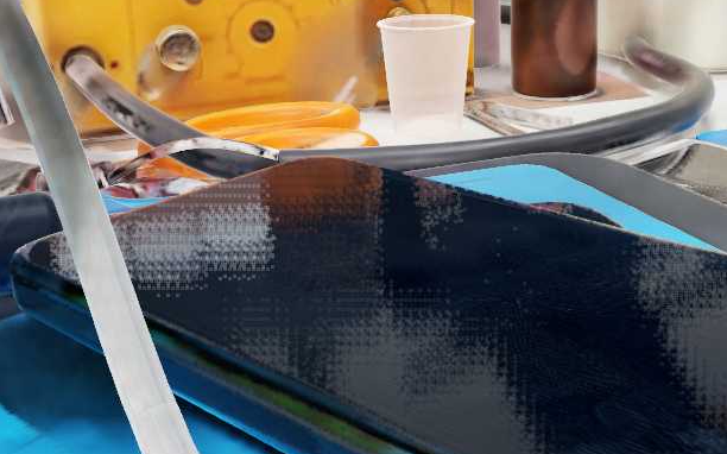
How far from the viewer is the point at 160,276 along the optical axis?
0.502 ft

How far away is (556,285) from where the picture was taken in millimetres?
145

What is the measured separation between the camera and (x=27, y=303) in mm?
161

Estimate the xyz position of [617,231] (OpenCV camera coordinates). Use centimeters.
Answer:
(4.0, 0.1, 16.5)

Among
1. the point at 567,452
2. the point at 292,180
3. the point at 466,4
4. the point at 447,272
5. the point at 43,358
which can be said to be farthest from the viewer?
the point at 466,4

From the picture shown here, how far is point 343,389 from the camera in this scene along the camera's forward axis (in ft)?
0.39

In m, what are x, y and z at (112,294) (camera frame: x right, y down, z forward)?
(-0.019, 0.005, 0.081)

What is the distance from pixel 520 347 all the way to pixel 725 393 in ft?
0.08

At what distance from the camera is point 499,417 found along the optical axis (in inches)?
4.43

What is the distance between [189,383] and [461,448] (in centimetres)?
4.1

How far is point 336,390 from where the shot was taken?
119 millimetres

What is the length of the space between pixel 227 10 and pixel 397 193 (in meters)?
0.23

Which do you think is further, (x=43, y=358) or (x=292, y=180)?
(x=292, y=180)

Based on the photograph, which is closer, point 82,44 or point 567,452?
point 567,452

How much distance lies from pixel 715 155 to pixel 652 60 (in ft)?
0.41

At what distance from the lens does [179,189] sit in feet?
1.02

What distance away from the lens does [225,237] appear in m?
0.17
